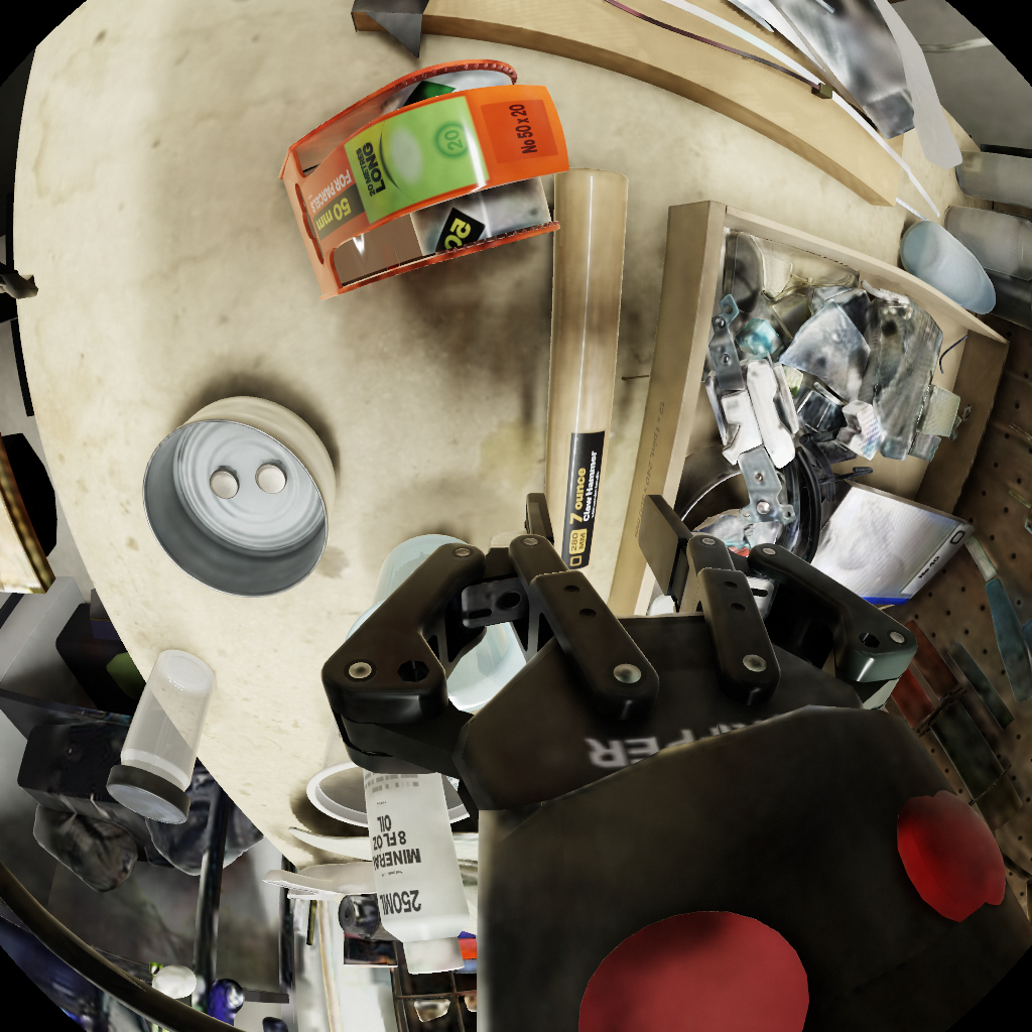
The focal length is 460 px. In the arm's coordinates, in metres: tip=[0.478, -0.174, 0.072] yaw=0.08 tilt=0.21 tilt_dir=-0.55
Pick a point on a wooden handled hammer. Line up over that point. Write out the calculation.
Wooden handled hammer: pixel (582, 426)
Going straight down, the gripper lands at: (567, 475)
Offset right in the image ≈ 0.005 m
Offset up in the image ≈ 0.023 m
Image right, in the arm's axes = (cos(yaw), sin(yaw)) = (cos(0.08), sin(0.08)) = (0.997, 0.080)
Image up, in the arm's axes = (-sin(yaw), cos(yaw)) = (-0.080, 0.997)
Move = offset right × image right + offset up × image up = 0.005 × (0.997, 0.080) + 0.023 × (-0.080, 0.997) = (0.003, 0.023) m
Goal = tip + move = (0.478, -0.174) + (0.003, 0.023) = (0.481, -0.151) m
Length of the move = √(0.003² + 0.023²) = 0.023 m
Lined up before moving (within 0.02 m)? 0.023 ≥ 0.02, so no
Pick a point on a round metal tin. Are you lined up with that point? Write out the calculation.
Round metal tin: pixel (222, 544)
Going straight down, the gripper lands at: (567, 475)
Offset right in the image ≈ -0.170 m
Offset up in the image ≈ -0.031 m
Image right, in the arm's axes = (cos(yaw), sin(yaw)) = (cos(0.08), sin(0.08)) = (0.997, 0.080)
Image up, in the arm's axes = (-sin(yaw), cos(yaw)) = (-0.080, 0.997)
Move = offset right × image right + offset up × image up = -0.170 × (0.997, 0.080) + (-0.031) × (-0.080, 0.997) = (-0.167, -0.045) m
Goal = tip + move = (0.478, -0.174) + (-0.167, -0.045) = (0.311, -0.219) m
Length of the move = √((-0.167)² + (-0.045)²) = 0.173 m
Lined up (within 0.02 m)? 0.173 ≥ 0.02, so no
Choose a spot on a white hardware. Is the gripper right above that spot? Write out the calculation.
White hardware: pixel (750, 384)
Going straight down, the gripper lands at: (567, 475)
Offset right in the image ≈ 0.071 m
Offset up in the image ≈ 0.049 m
Image right, in the arm's axes = (cos(yaw), sin(yaw)) = (cos(0.08), sin(0.08)) = (0.997, 0.080)
Image up, in the arm's axes = (-sin(yaw), cos(yaw)) = (-0.080, 0.997)
Move = offset right × image right + offset up × image up = 0.071 × (0.997, 0.080) + 0.049 × (-0.080, 0.997) = (0.067, 0.055) m
Goal = tip + move = (0.478, -0.174) + (0.067, 0.055) = (0.545, -0.119) m
Length of the move = √(0.067² + 0.055²) = 0.087 m
Lined up (within 0.02 m)? 0.087 ≥ 0.02, so no
